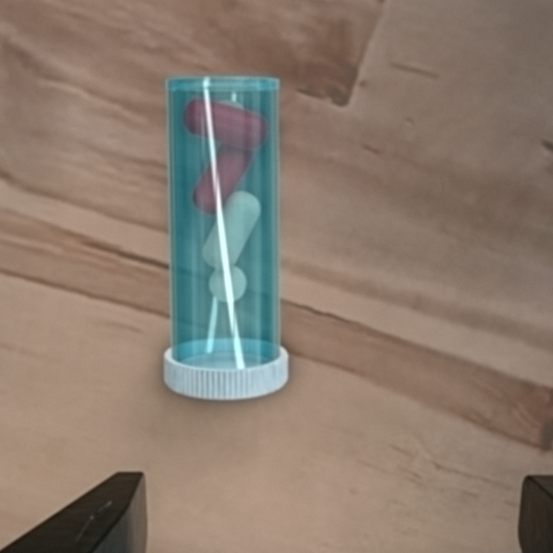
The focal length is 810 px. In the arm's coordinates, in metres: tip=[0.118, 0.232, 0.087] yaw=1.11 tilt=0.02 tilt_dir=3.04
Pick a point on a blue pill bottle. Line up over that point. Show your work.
Blue pill bottle: at (223, 282)
Where the gripper would land: (298, 338)
Gap right in the picture: about -0.016 m
Gap up in the picture: about 0.019 m
Picture right, in the arm's axes = (cos(yaw), sin(yaw)) = (cos(1.11), sin(1.11)) = (0.445, 0.896)
Picture up, in the arm's axes = (-sin(yaw), cos(yaw)) = (-0.896, 0.445)
Move = gap right * picture right + gap up * picture up = -0.016 * (0.445, 0.896) + 0.019 * (-0.896, 0.445) = (-0.024, -0.006) m
New position = tip + move = (0.118, 0.232) + (-0.024, -0.006) = (0.094, 0.226) m
Distance to move = sqrt((-0.024)^2 + (-0.006)^2) = 0.025 m
Lined up before moving (within 0.02 m)? 0.025 >= 0.02, so no
